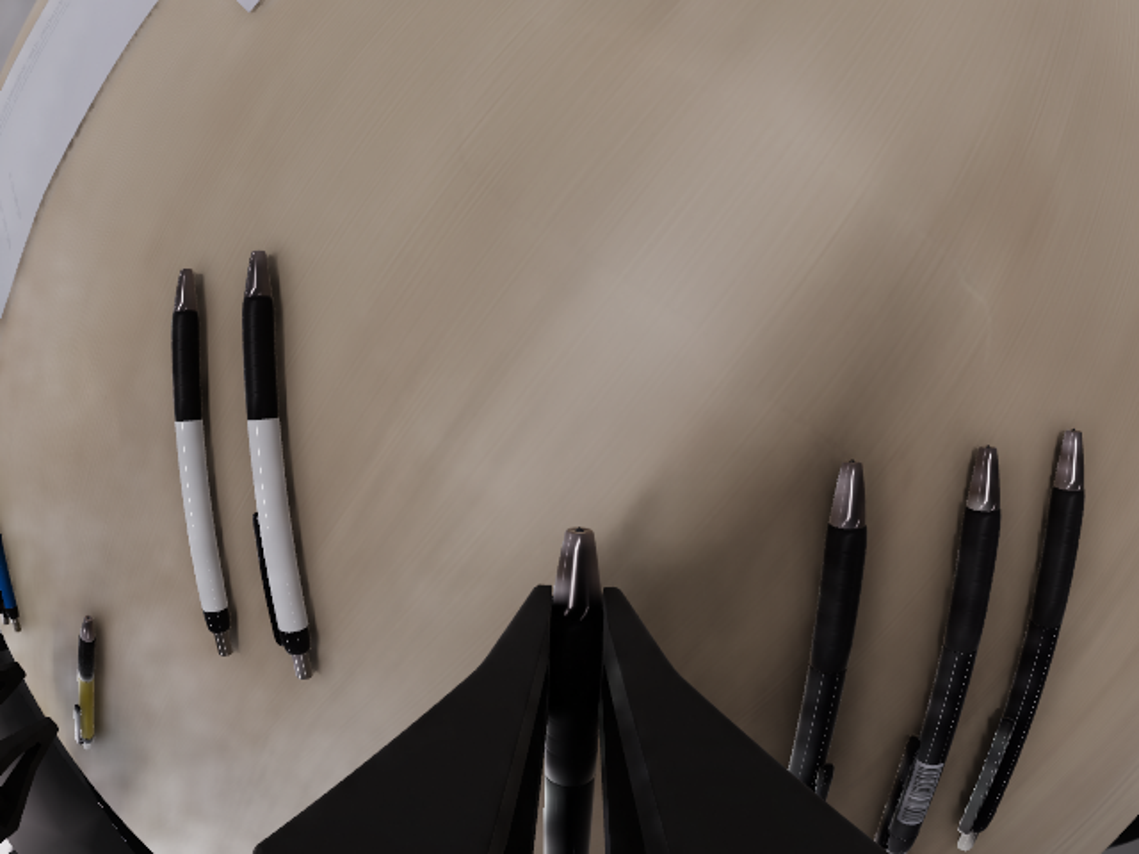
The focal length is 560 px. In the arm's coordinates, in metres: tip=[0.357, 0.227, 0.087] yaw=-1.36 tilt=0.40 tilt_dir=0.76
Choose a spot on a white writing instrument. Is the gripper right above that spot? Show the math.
White writing instrument: at (269, 491)
Spot straight below the gripper: (608, 549)
Offset right in the image: about -0.103 m
Offset up in the image: about 0.008 m
Image right, in the arm's axes = (cos(yaw), sin(yaw)) = (cos(-1.36), sin(-1.36)) = (0.209, -0.978)
Image up, in the arm's axes = (-sin(yaw), cos(yaw)) = (0.978, 0.209)
Move = offset right * image right + offset up * image up = -0.103 * (0.209, -0.978) + 0.008 * (0.978, 0.209) = (-0.014, 0.102) m
Goal = tip + move = (0.357, 0.227) + (-0.014, 0.102) = (0.343, 0.329) m
Length of the move = sqrt((-0.014)^2 + 0.102^2) = 0.103 m
Lined up (within 0.02 m)? 0.103 >= 0.02, so no
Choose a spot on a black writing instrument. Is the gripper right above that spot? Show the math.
Black writing instrument: at (828, 632)
Spot straight below the gripper: (608, 549)
Offset right in the image: about 0.058 m
Offset up in the image: about -0.015 m
Image right, in the arm's axes = (cos(yaw), sin(yaw)) = (cos(-1.36), sin(-1.36)) = (0.209, -0.978)
Image up, in the arm's axes = (-sin(yaw), cos(yaw)) = (0.978, 0.209)
Move = offset right * image right + offset up * image up = 0.058 * (0.209, -0.978) + (-0.015) * (0.978, 0.209) = (-0.003, -0.060) m
Goal = tip + move = (0.357, 0.227) + (-0.003, -0.060) = (0.354, 0.167) m
Length of the move = sqrt((-0.003)^2 + (-0.060)^2) = 0.060 m
Lined up (within 0.02 m)? 0.060 >= 0.02, so no
